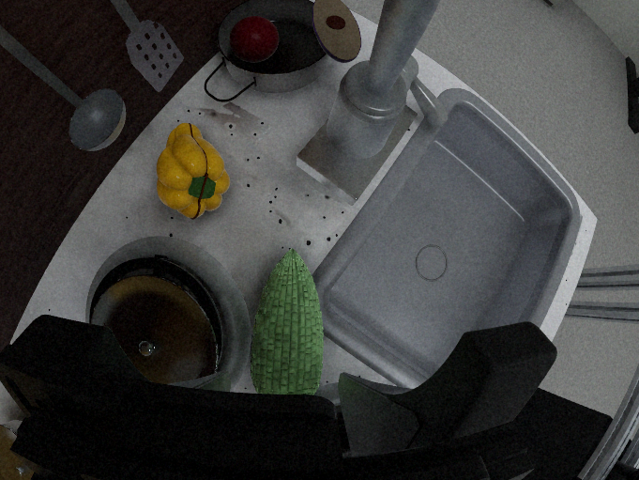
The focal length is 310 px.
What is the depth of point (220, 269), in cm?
19.5
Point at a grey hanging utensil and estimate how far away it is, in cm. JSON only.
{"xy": [109, 120], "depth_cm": 16.1}
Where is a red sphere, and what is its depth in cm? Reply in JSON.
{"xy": [261, 34], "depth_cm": 19.1}
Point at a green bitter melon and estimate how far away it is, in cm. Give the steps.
Position in the image: (294, 299)
Edge pixels: (254, 321), (322, 321)
Size in pixels = 322 − 254 = 68 px
Physical size ≈ 3.8 cm
Depth = focal length × physical size ÷ size in pixels = 310 × 3.8 ÷ 68 = 17.3 cm
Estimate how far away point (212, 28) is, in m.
0.20
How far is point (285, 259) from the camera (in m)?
0.17
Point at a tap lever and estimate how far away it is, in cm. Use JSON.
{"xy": [436, 113], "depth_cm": 18.9}
